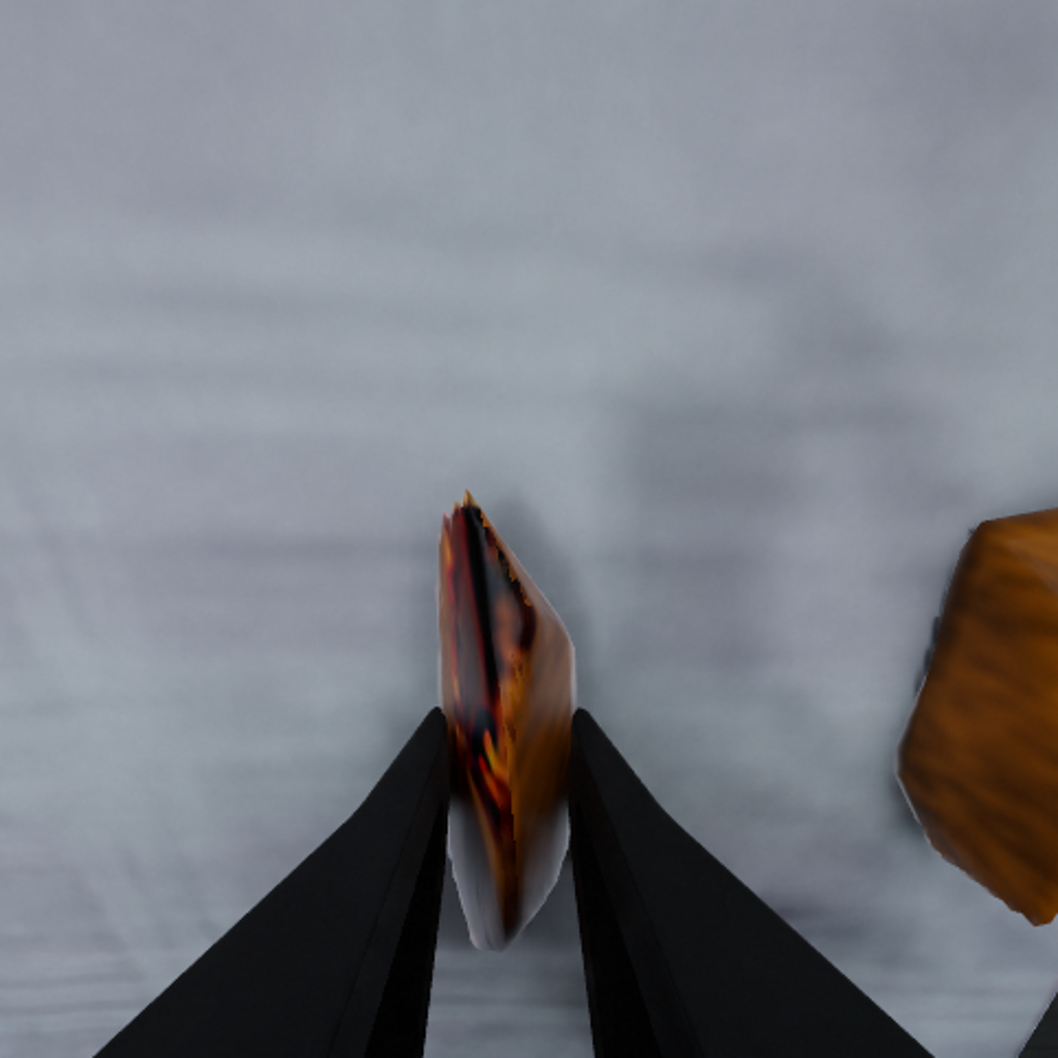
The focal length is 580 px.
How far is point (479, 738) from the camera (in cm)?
7.9
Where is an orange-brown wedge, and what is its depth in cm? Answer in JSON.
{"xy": [525, 793], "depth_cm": 7.8}
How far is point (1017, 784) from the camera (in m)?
0.107
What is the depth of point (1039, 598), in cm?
10.1
